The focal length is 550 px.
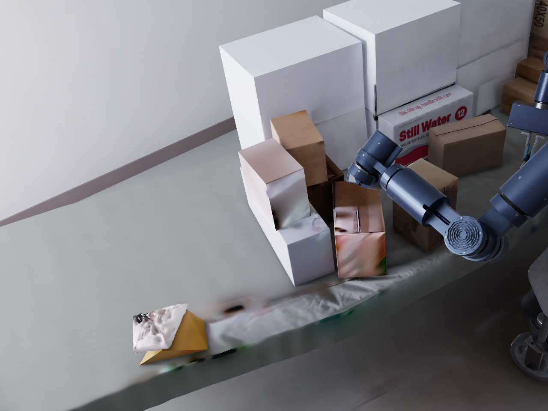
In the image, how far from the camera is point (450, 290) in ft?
6.901

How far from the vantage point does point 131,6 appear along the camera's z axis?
260.2 centimetres

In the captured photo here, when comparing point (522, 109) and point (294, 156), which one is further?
point (522, 109)

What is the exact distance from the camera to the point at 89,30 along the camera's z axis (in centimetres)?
254.8

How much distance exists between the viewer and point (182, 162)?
10.077 ft

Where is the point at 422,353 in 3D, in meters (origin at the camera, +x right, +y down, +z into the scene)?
(0.517, 0.514, 1.908)

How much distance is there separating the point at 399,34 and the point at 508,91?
0.575 metres

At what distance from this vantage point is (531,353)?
169.1 centimetres

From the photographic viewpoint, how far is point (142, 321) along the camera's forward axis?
1.401 m

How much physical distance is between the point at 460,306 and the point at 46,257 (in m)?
1.470

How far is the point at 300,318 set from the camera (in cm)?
145.9

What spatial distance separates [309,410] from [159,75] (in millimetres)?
1847

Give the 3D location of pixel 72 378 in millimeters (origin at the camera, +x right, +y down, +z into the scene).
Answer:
(-519, 444, 1413)

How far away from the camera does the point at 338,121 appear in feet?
6.020

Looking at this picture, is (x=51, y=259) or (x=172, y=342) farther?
(x=51, y=259)

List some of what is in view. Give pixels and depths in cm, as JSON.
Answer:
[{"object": "gold white packaging", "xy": [157, 332], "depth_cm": 136.4}, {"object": "white carton", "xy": [321, 85], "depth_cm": 172.9}, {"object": "brown cardboard box", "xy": [469, 150], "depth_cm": 176.4}]

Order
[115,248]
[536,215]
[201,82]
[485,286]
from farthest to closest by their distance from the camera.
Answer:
[201,82] > [485,286] > [115,248] > [536,215]

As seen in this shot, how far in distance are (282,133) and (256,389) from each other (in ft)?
2.950
